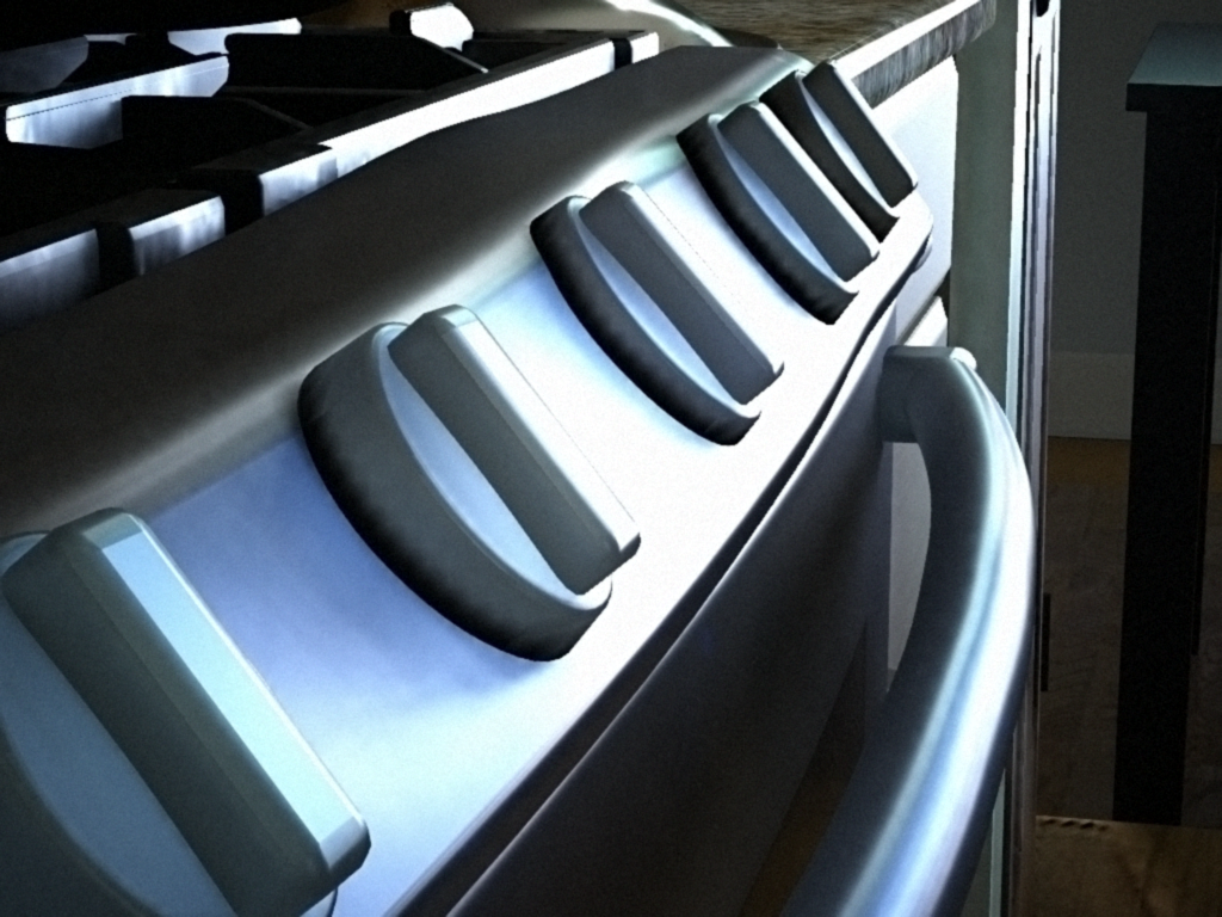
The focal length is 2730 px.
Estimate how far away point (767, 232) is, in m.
0.624
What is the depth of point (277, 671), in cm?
34.6
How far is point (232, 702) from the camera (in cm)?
28.4
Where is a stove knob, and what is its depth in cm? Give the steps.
Position in the image: (705, 337)
Edge pixels: (562, 199), (754, 423)
Apparent span = sqrt((754 - 562)^2 + (423 - 199)^2) = 295 px
True span: about 5.7 cm
Distance from the camera = focal length * true span / apparent span = 2730 * 5.7 / 295 = 52.7 cm
